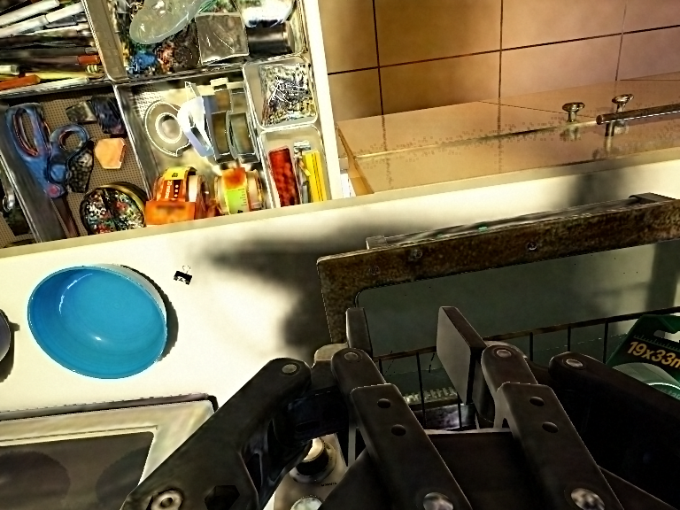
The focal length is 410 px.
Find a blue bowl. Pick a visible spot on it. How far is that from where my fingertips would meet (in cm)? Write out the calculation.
Where the fingertips would meet: at (398, 328), depth ≈ 16.9 cm
Blue bowl: at (109, 301), depth ≈ 39.5 cm
Forward = object depth − fingertip depth = 39.5 − 16.9 = 22.6 cm
Right of the fingertips ≈ -24.8 cm
Down from the fingertips ≈ 1.5 cm
Straight-line distance = √(forward² + right² + down²) = √(22.6² + (-24.8)² + 1.5²) = 33.6 cm
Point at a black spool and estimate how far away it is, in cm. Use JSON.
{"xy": [260, 46], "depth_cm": 46.1}
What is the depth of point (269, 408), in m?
0.100
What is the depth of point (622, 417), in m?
0.111
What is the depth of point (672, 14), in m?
1.174
